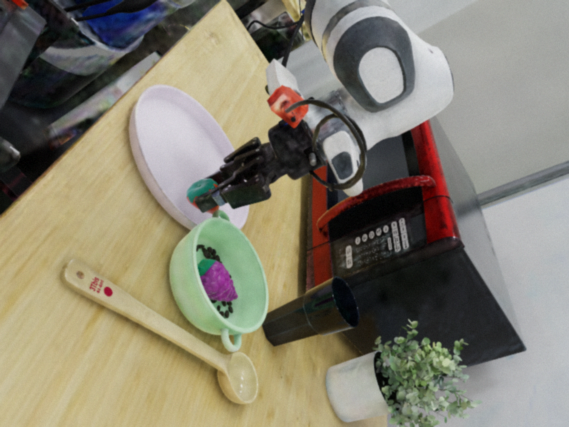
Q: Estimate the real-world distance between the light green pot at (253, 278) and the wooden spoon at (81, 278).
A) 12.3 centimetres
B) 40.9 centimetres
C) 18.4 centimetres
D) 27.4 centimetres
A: D
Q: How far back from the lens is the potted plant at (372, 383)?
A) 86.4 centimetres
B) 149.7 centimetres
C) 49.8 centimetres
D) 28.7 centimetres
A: A
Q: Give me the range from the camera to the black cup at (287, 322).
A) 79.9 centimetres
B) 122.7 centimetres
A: A
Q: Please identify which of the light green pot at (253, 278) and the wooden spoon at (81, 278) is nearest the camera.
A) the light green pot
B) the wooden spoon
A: B
